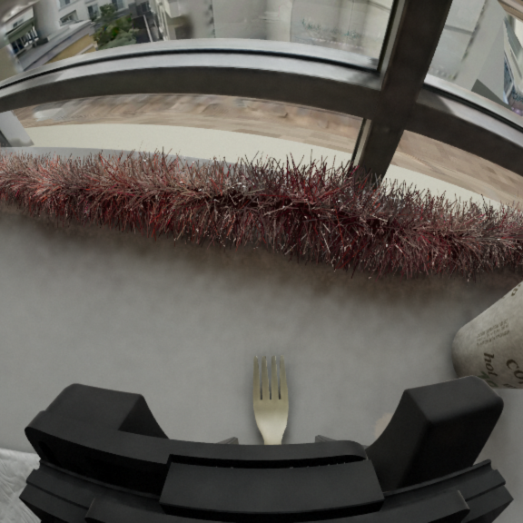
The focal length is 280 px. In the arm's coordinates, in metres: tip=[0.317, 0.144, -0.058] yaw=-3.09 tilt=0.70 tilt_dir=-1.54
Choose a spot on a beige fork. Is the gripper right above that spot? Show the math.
Beige fork: at (278, 417)
Going straight down, the gripper lands at: (276, 435)
Gap right in the image ≈ 0.002 m
Gap up in the image ≈ 0.013 m
Image right, in the arm's axes = (cos(yaw), sin(yaw)) = (cos(-3.09), sin(-3.09)) = (-0.999, -0.052)
Image up, in the arm's axes = (-sin(yaw), cos(yaw)) = (0.052, -0.999)
Move = gap right × image right + gap up × image up = 0.002 × (-0.999, -0.052) + 0.013 × (0.052, -0.999) = (-0.001, -0.013) m
Goal = tip + move = (0.317, 0.144) + (-0.001, -0.013) = (0.316, 0.131) m
Length of the move = √((-0.001)² + (-0.013)²) = 0.013 m
Lined up (within 0.02 m)? 0.013 < 0.02, so yes
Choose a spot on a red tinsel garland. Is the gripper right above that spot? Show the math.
Red tinsel garland: at (408, 232)
Going straight down, the gripper lands at: (276, 435)
Gap right in the image ≈ 0.109 m
Gap up in the image ≈ 0.143 m
Image right, in the arm's axes = (cos(yaw), sin(yaw)) = (cos(-3.09), sin(-3.09)) = (-0.999, -0.052)
Image up, in the arm's axes = (-sin(yaw), cos(yaw)) = (0.052, -0.999)
Move = gap right × image right + gap up × image up = 0.109 × (-0.999, -0.052) + 0.143 × (0.052, -0.999) = (-0.101, -0.149) m
Goal = tip + move = (0.317, 0.144) + (-0.101, -0.149) = (0.216, -0.005) m
Length of the move = √((-0.101)² + (-0.149)²) = 0.180 m
Lined up (within 0.02 m)? 0.180 ≥ 0.02, so no
